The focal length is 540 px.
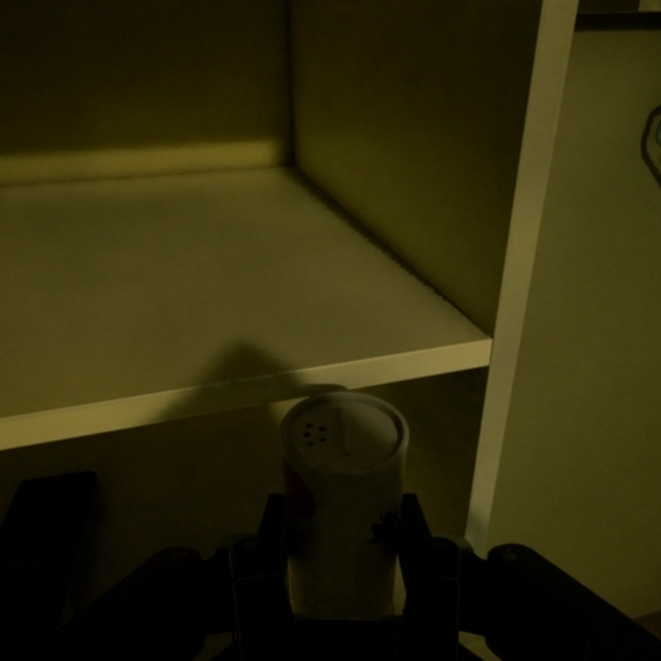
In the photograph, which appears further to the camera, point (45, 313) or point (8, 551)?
point (8, 551)

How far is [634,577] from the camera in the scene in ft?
3.688

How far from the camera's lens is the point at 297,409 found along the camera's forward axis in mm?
180

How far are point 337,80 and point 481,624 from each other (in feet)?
1.151

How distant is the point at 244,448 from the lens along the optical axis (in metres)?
0.445

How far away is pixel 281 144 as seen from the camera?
1.791 ft

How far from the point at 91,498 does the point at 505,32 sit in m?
0.364

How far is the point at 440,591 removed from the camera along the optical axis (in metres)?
0.122

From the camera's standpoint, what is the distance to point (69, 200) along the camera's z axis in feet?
1.450

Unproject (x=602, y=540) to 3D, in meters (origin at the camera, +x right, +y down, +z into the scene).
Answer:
(0.523, 0.404, 1.034)

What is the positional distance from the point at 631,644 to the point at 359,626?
2.19 inches

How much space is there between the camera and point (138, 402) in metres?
0.192

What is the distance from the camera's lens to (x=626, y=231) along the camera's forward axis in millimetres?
730

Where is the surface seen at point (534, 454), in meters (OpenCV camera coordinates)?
(0.332, 0.203, 0.877)

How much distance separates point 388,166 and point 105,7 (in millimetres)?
323

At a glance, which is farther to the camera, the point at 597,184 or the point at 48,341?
the point at 597,184

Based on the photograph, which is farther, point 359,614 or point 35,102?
point 35,102

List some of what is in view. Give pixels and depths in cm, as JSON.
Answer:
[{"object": "shaker can", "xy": [327, 554], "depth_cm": 17.0}]
